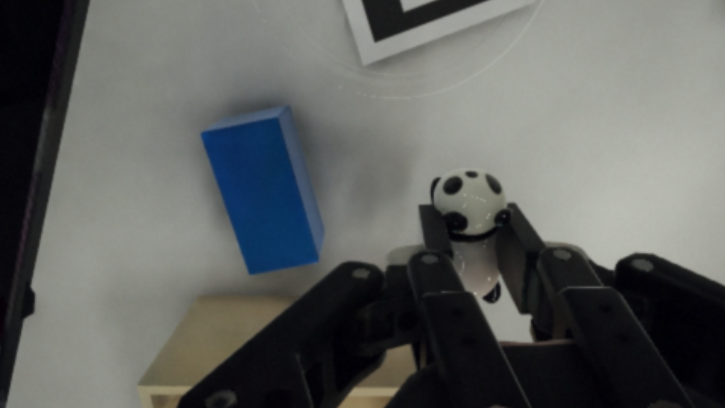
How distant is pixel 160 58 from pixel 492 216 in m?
0.146

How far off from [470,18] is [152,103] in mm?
135

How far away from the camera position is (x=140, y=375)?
259 millimetres

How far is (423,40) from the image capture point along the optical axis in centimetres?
18.9

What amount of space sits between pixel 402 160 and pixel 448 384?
139mm

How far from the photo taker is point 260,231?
7.56 inches

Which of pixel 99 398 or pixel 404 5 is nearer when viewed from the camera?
pixel 404 5

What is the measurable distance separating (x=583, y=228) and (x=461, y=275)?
0.285ft

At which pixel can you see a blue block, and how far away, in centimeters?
[267,200], 18.7 centimeters

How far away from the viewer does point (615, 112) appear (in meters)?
0.199

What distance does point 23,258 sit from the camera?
0.877ft

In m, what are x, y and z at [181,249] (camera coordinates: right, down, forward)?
(-0.085, 0.021, 0.231)

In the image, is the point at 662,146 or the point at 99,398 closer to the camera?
the point at 662,146

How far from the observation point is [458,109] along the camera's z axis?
0.662 feet

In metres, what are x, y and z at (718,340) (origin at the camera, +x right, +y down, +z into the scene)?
(0.078, 0.030, 0.102)

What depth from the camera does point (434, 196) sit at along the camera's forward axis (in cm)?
16.3

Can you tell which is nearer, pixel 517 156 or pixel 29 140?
pixel 517 156

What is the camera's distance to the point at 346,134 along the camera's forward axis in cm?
20.7
